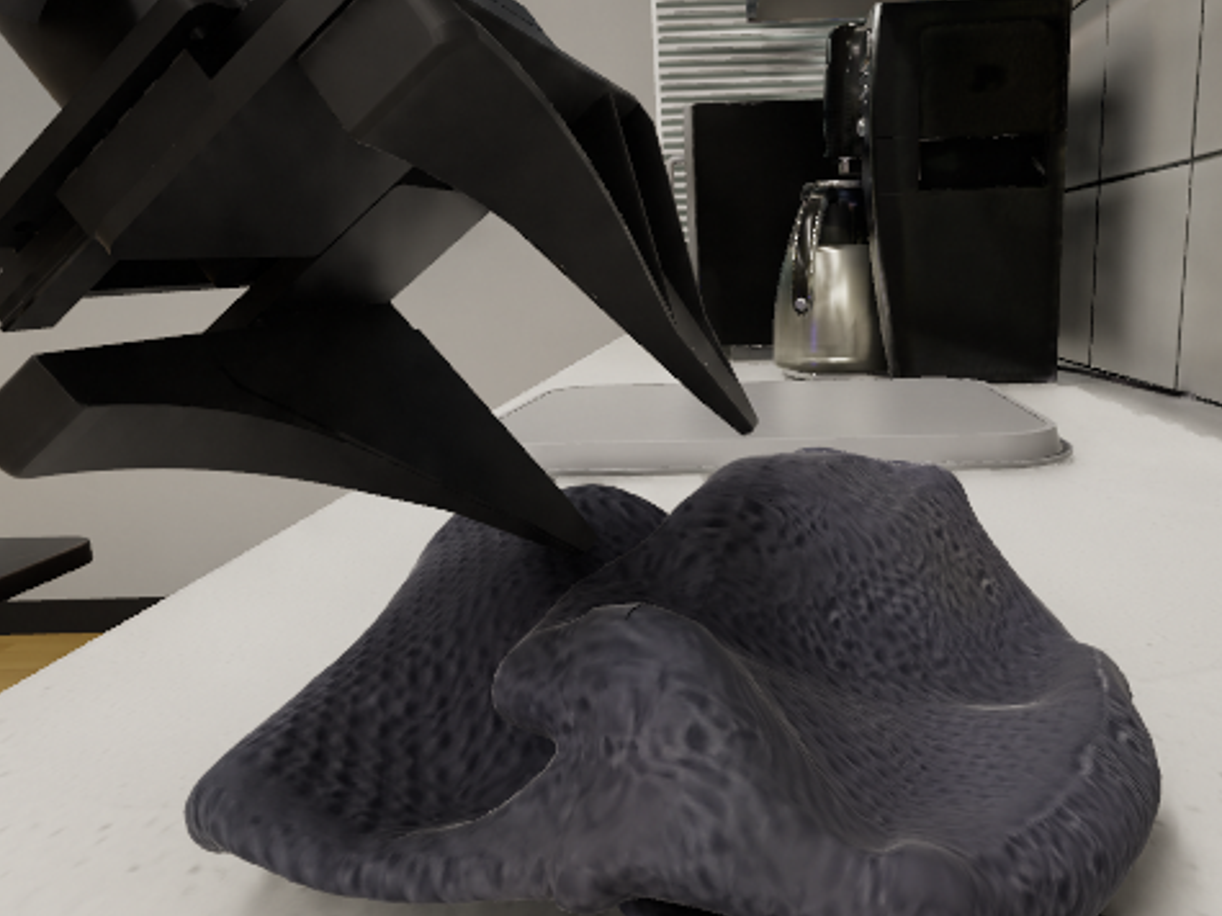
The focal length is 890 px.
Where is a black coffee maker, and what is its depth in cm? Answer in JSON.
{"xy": [940, 238], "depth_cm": 86.2}
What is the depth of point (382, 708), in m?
0.19
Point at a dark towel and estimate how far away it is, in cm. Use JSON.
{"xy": [911, 755], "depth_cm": 17.0}
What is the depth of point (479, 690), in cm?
19.0
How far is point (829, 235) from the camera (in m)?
0.92
